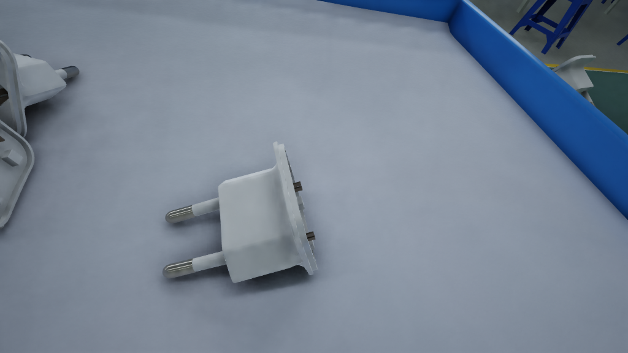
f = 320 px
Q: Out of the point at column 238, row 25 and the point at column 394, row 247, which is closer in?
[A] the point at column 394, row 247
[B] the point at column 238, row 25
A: A
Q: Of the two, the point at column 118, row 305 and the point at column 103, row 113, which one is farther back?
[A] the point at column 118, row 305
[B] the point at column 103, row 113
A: B
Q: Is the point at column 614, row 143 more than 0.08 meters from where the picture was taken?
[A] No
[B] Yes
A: B
